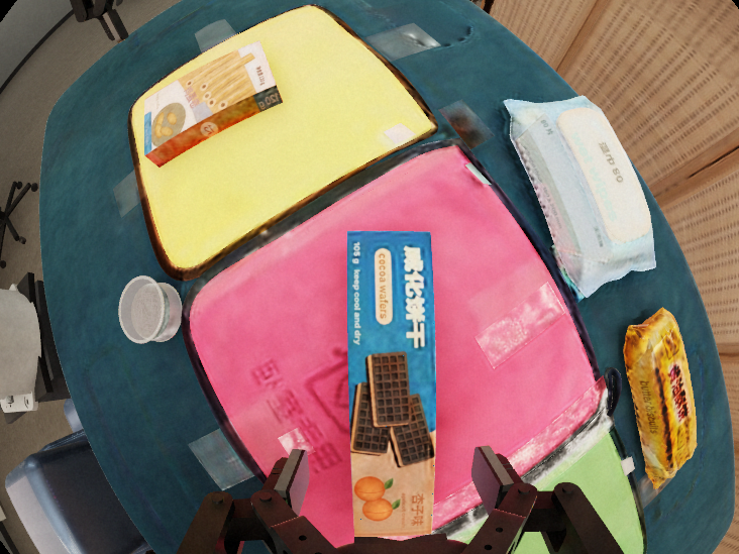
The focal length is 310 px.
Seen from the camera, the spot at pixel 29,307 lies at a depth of 9.3 inches.
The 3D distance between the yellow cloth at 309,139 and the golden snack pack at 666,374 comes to 15.1 inches.
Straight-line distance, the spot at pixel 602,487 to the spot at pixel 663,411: 3.8 inches.
